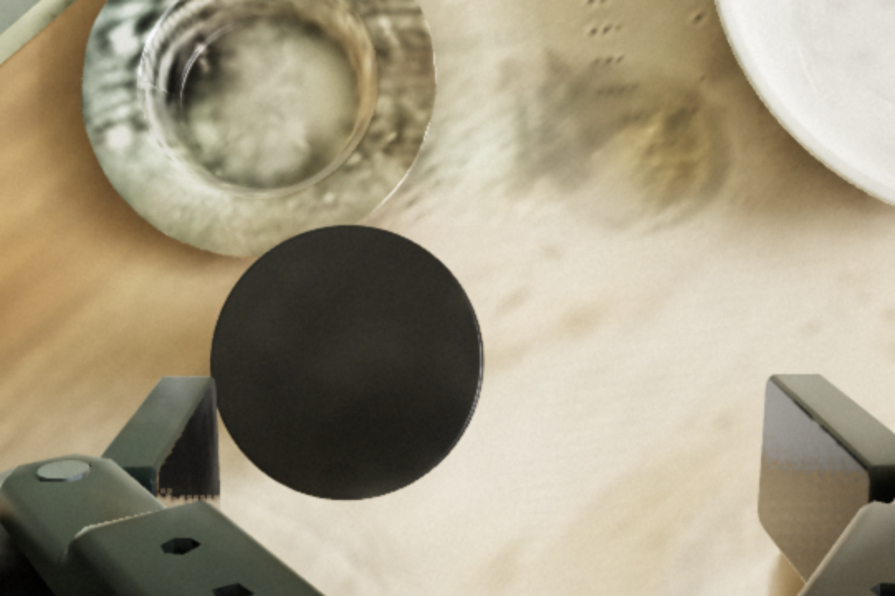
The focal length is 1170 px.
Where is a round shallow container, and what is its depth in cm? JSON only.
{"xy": [315, 118], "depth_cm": 33.1}
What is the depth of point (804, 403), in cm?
14.3
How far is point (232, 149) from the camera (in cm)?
33.0
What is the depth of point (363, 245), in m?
0.216
